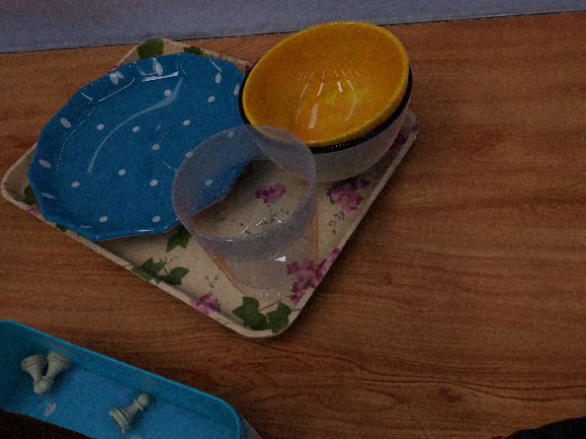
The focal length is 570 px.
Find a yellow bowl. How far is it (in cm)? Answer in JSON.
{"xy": [328, 79], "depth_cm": 42.7}
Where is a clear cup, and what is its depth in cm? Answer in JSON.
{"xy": [270, 168], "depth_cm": 36.5}
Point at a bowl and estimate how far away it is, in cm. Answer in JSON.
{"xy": [338, 160], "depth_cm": 36.0}
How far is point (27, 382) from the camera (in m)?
0.384
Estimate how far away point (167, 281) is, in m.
0.405
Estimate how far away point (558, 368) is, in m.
0.318
